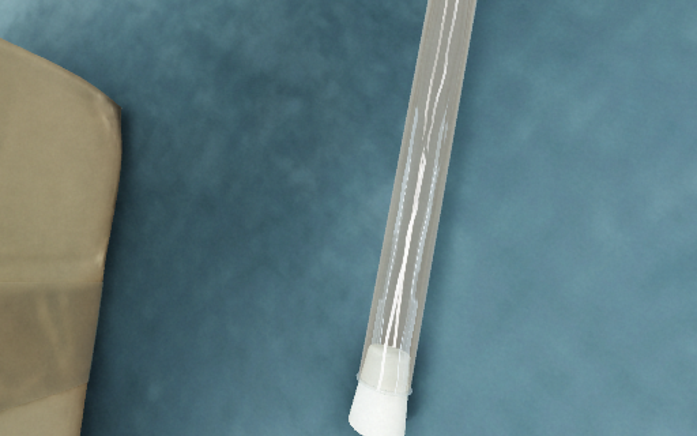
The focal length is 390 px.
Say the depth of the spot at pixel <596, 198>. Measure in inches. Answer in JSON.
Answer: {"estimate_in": 5.8}
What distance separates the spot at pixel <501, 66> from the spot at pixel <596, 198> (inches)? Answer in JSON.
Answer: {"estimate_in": 2.4}
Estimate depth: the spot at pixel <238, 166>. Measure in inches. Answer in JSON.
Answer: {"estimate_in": 6.7}
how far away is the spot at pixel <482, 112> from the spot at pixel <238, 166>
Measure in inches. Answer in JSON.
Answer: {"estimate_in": 4.1}
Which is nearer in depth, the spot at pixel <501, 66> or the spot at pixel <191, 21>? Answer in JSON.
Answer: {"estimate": "spot at pixel <501, 66>"}
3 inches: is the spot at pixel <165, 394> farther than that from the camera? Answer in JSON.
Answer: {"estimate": true}
